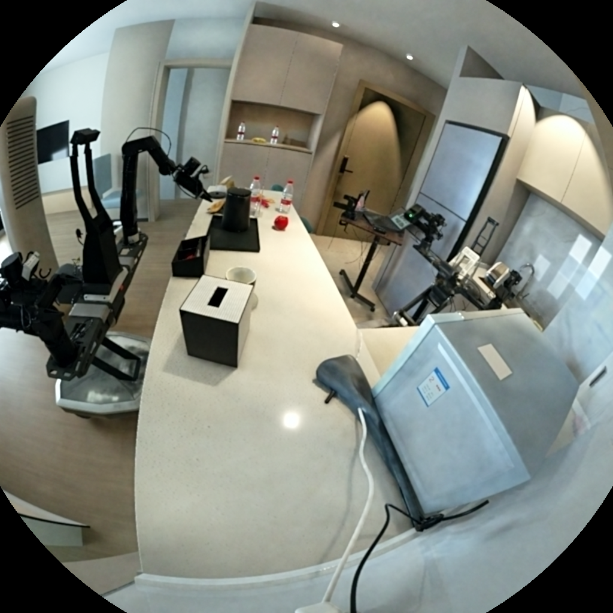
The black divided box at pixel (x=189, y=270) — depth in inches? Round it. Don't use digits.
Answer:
Twenty-nine inches
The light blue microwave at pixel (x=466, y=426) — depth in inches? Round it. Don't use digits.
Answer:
Eleven inches
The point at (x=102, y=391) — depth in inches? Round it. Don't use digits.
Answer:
Thirty-four inches
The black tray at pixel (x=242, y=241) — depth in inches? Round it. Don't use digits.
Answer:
Forty inches
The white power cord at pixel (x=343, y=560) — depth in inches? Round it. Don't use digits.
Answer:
Seven inches
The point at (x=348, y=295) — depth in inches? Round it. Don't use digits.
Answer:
Ninety-five inches
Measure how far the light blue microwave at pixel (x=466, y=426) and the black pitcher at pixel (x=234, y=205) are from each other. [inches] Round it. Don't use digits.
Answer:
Forty-three inches
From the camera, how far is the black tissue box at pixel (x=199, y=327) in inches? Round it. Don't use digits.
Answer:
Nineteen inches
